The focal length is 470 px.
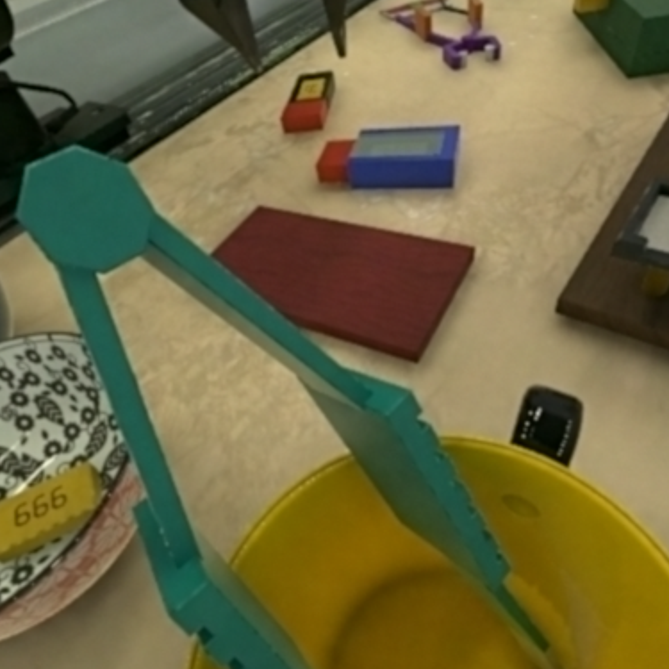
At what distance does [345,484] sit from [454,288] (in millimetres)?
162

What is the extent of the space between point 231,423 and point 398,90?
0.363m

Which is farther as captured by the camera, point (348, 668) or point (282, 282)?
point (282, 282)

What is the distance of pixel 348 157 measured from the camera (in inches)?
13.06

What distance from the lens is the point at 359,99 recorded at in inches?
17.58

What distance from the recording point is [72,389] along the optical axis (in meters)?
0.214

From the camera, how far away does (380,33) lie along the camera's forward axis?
555 mm

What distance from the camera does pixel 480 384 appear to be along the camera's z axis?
0.214 m

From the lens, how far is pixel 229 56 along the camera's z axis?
57.8cm

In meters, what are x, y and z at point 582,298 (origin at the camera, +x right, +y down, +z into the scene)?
(0.120, -0.015, 0.219)

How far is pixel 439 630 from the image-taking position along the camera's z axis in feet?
0.482

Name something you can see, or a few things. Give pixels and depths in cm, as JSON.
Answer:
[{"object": "sleeve", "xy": [439, 163], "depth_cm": 31.1}, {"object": "rectangular container", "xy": [295, 113], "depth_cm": 41.5}]

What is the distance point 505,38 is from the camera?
0.482 meters

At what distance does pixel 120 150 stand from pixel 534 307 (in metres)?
0.398

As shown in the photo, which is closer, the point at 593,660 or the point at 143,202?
the point at 143,202

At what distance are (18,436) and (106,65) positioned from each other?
23.34 inches

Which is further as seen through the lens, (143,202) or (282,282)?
(282,282)

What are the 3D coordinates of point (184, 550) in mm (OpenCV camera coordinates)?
(-19, 29, 61)
